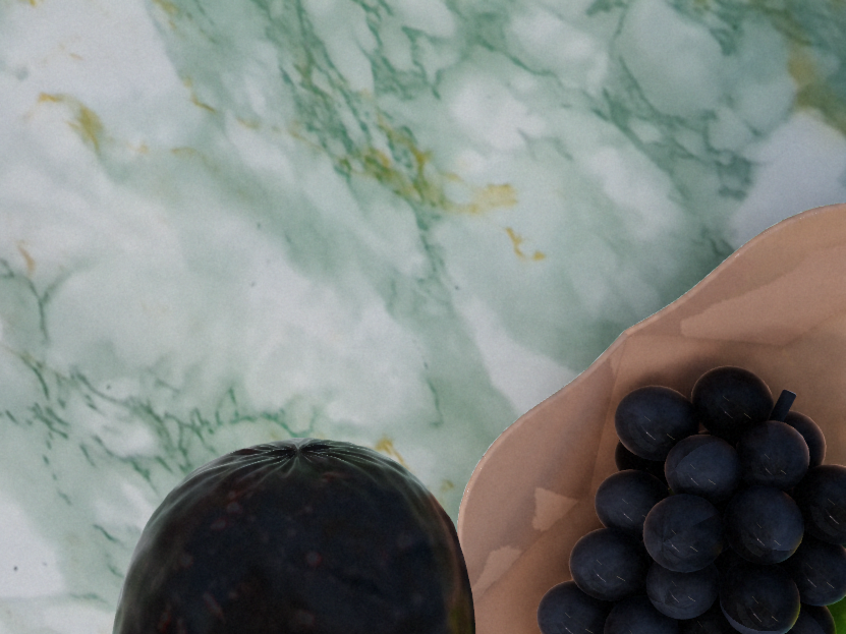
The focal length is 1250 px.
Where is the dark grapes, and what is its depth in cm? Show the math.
Pixel: (703, 581)
Opposite edges: (598, 519), (828, 610)
Size in the image = sqrt((828 - 598)^2 + (610 - 519)^2) = 247 px
True size ≈ 6.0 cm
Distance from the camera = focal length * true size / size in the image = 1250 * 6.0 / 247 = 30.4 cm
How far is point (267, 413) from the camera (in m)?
0.370
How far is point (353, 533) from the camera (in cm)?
15.4
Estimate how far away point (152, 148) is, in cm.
35.3
